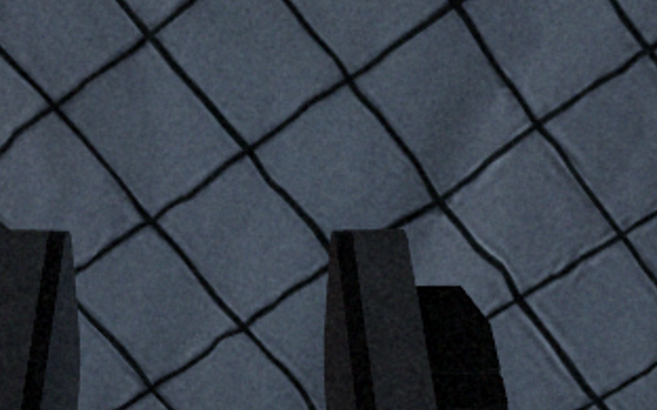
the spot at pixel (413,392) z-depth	128 mm.
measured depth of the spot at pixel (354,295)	137 mm.
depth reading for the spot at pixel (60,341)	138 mm.
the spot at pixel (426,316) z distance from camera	141 mm.
